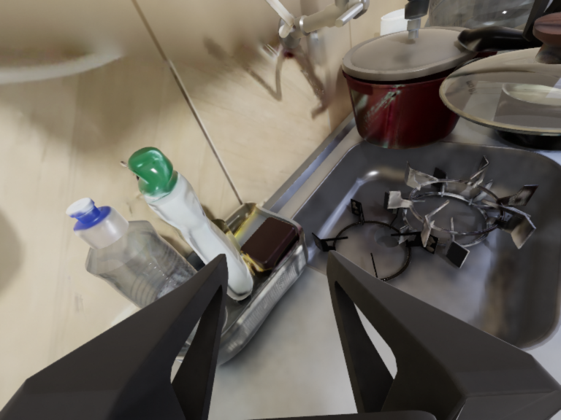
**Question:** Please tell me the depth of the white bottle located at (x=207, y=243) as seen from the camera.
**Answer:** Approximately 24.7cm.

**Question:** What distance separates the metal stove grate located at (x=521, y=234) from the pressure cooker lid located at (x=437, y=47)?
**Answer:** Approximately 34.7cm.

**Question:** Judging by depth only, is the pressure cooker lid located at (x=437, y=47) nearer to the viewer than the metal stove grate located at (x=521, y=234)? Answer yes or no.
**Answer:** No.

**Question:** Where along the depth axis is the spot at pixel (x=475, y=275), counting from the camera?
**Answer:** Approximately 40.6cm.

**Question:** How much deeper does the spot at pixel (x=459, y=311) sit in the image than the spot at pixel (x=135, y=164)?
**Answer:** Approximately 18.4cm.

